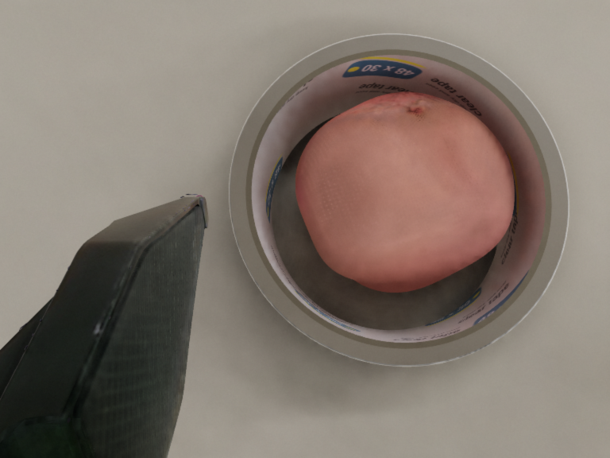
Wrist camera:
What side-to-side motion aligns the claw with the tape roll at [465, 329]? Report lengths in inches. right 0.9
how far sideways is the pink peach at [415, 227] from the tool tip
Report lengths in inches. right 0.3
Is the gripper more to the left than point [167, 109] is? no
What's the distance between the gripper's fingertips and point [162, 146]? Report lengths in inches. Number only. 5.4
